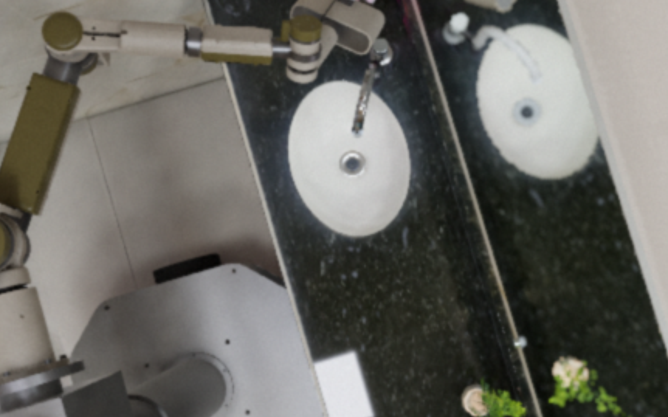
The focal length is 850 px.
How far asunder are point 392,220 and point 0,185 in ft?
2.534

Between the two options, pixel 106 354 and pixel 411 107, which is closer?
pixel 411 107

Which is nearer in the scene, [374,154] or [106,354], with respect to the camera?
[374,154]

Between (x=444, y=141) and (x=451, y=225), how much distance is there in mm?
178

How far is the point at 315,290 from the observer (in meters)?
1.760

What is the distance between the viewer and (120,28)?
1330mm

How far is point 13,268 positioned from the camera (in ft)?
4.123

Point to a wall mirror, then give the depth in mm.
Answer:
(502, 78), 1027 mm

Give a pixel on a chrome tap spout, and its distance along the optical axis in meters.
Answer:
[368,84], 1.557 meters

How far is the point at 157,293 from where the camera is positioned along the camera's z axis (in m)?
2.221

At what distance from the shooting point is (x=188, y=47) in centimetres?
133.1

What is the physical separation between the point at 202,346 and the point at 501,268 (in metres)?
0.972

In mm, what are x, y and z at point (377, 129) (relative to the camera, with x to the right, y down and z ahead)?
(96, -175, 1885)

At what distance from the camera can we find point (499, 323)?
1658mm

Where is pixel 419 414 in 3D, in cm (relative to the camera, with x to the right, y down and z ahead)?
(17.4, 42.2, 173.3)

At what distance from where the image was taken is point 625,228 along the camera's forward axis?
0.711 meters

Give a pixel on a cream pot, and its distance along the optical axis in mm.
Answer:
(471, 397), 1691 mm

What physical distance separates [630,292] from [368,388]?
3.450 ft

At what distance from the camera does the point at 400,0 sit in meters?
1.729
